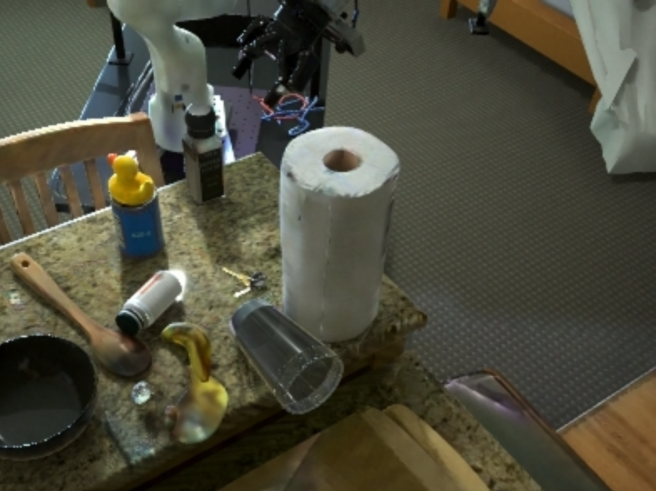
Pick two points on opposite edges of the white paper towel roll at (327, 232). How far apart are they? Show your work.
Actual size ~ 14.5 cm
Opposite edges: (280, 225), (387, 241)
Size in pixels = sqrt((387 - 280)**2 + (241 - 225)**2) = 108 px
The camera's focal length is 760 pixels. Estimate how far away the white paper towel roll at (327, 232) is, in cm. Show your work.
Distance = focal length * actual size / size in pixels = 760 * 14.5 / 108 = 102.0 cm
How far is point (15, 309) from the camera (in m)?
1.16
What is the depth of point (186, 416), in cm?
102.4
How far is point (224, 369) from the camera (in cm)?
109.5
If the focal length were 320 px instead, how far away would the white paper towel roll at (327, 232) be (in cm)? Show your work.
Distance = focal length * actual size / size in pixels = 320 * 14.5 / 108 = 43.0 cm
